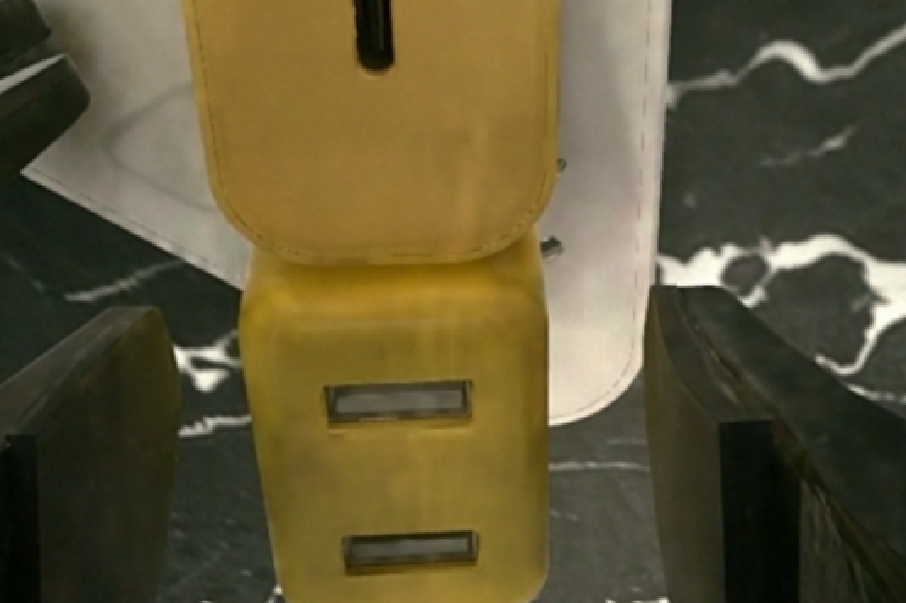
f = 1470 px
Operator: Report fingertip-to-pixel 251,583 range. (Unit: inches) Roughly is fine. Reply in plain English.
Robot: Looks like 6 in.
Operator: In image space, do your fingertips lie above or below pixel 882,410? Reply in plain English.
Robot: The fingertips appear above pixel 882,410 in the image.
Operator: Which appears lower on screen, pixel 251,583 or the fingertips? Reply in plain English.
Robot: Pixel 251,583 is lower in the shot.
